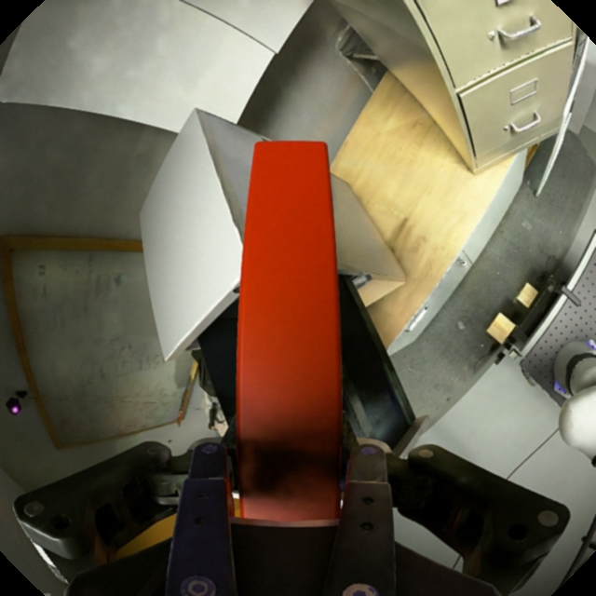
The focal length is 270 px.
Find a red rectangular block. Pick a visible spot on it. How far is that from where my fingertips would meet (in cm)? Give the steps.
Where the fingertips would meet: pixel (291, 428), depth ≈ 12.3 cm
Red rectangular block: pixel (280, 211), depth ≈ 11.4 cm
Forward = object depth − fingertip depth = 11.4 − 12.3 = -0.9 cm
Right of the fingertips ≈ -0.5 cm
Down from the fingertips ≈ -10.2 cm
Straight-line distance = √(forward² + right² + down²) = √((-0.9)² + (-0.5)² + (-10.2)²) = 10.3 cm
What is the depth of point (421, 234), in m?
0.825
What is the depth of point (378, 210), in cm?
92.4
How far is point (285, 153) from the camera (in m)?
0.125
